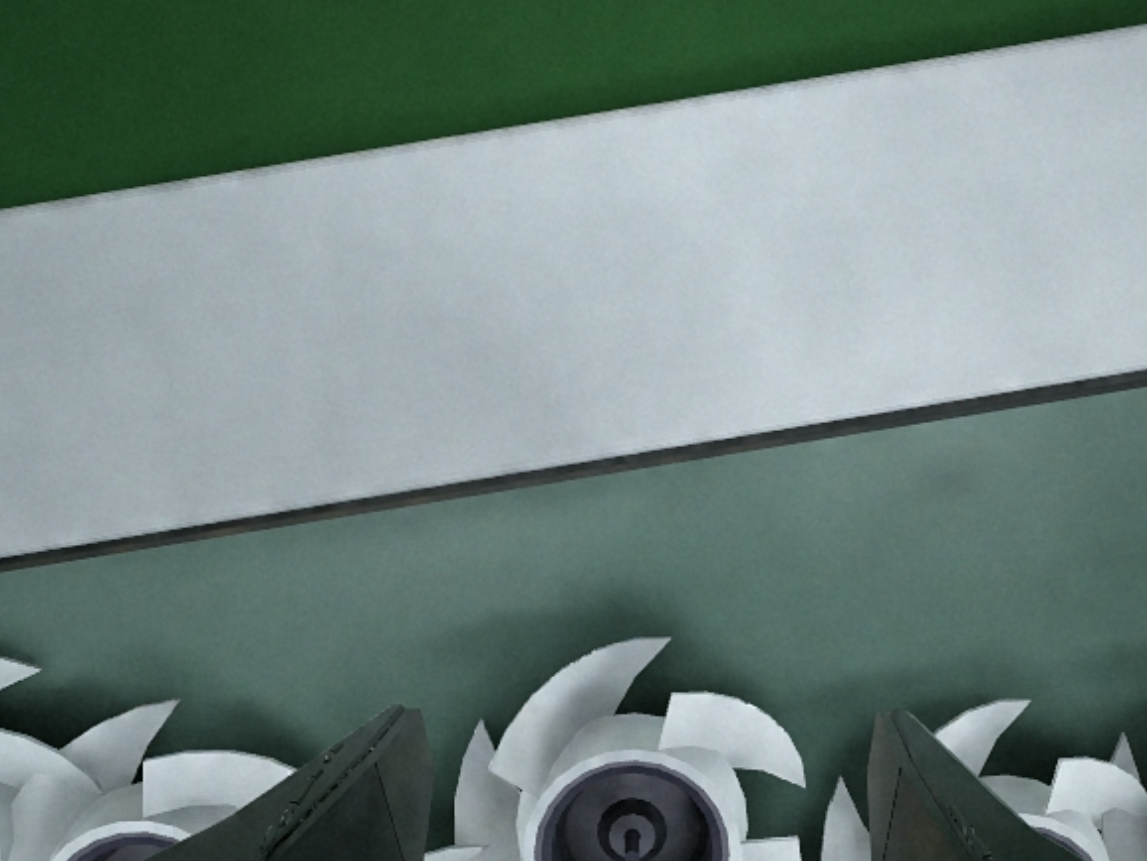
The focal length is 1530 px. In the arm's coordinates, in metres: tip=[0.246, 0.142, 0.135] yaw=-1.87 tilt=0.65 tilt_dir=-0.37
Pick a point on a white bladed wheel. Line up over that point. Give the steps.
White bladed wheel: pixel (600, 838)
Going straight down, the gripper lands at: (642, 587)
Gap right in the image ~ -0.005 m
Gap up in the image ~ -0.028 m
Image right, in the arm's axes = (cos(yaw), sin(yaw)) = (cos(-1.87), sin(-1.87)) = (-0.295, -0.956)
Image up, in the arm's axes = (-sin(yaw), cos(yaw)) = (0.956, -0.295)
Move = gap right * image right + gap up * image up = -0.005 * (-0.295, -0.956) + (-0.028) * (0.956, -0.295) = (-0.025, 0.013) m
New position = tip + move = (0.246, 0.142) + (-0.025, 0.013) = (0.221, 0.155) m
Length of the move = sqrt((-0.025)**2 + 0.013**2) = 0.028 m
Already lined up (within 0.02 m)? 0.028 >= 0.02, so no
